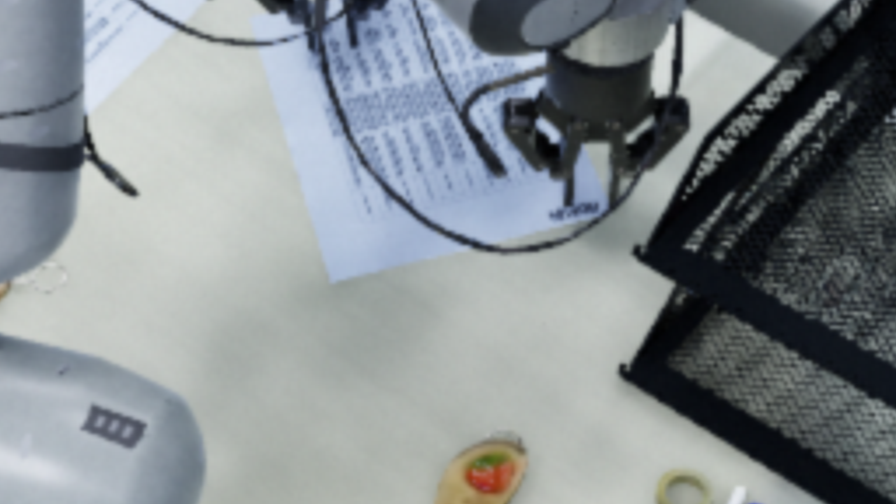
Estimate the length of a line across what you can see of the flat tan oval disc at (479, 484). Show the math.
Real span: about 5.0 cm
Endpoints: (448, 464), (507, 503)
Span in the image = sqrt((507 - 448)^2 + (503 - 464)^2) = 71 px
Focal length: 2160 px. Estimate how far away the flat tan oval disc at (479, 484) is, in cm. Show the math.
Distance = focal length * real span / span in the image = 2160 * 5.0 / 71 = 152.1 cm
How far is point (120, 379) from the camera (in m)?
1.05
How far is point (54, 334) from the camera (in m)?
1.55
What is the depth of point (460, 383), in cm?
151.8
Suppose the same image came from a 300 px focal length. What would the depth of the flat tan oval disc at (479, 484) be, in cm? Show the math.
Distance = focal length * real span / span in the image = 300 * 5.0 / 71 = 21.1 cm
